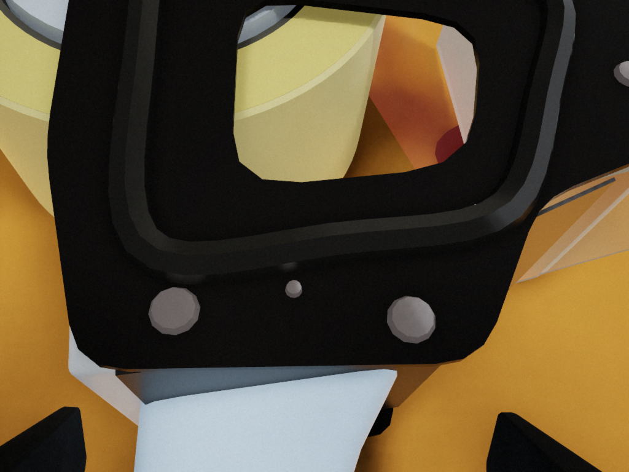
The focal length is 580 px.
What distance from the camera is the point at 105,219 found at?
92mm

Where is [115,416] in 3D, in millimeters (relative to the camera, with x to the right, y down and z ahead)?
(-51, 46, 148)

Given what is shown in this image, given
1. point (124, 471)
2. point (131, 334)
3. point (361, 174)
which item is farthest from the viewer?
point (361, 174)

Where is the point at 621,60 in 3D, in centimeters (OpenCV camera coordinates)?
(6.1, -3.5, 11.5)

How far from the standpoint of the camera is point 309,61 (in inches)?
4.64

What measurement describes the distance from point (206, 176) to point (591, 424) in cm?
12.4

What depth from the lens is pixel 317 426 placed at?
102 mm

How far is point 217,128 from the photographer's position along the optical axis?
102 millimetres

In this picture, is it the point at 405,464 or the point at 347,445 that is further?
the point at 405,464

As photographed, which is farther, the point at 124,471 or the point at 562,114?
the point at 124,471

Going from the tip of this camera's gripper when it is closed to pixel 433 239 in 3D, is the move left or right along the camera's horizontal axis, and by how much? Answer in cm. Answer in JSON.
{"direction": "right", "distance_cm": 2.4}

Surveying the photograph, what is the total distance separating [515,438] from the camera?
9.9cm

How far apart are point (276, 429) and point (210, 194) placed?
42mm

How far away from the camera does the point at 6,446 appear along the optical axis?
0.286 ft

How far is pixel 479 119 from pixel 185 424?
0.075 meters

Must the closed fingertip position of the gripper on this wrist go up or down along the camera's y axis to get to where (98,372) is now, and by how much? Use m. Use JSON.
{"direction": "up", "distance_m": 0.018}

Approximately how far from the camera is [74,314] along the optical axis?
0.085 metres

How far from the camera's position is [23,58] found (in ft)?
0.373

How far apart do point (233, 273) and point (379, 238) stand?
0.023 m

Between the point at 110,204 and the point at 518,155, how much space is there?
6.8 centimetres

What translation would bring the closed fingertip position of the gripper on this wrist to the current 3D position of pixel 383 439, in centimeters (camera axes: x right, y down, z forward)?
(2.3, 1.5, 4.1)

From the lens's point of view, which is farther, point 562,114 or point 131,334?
point 562,114

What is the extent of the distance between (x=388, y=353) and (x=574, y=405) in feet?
0.319

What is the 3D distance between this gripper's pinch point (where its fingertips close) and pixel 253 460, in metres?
0.012

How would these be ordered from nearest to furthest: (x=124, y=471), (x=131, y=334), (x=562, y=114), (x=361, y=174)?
1. (x=131, y=334)
2. (x=562, y=114)
3. (x=124, y=471)
4. (x=361, y=174)

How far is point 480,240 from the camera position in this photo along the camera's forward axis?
94mm

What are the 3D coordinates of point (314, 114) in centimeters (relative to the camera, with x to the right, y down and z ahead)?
(0.0, -2.6, 12.5)
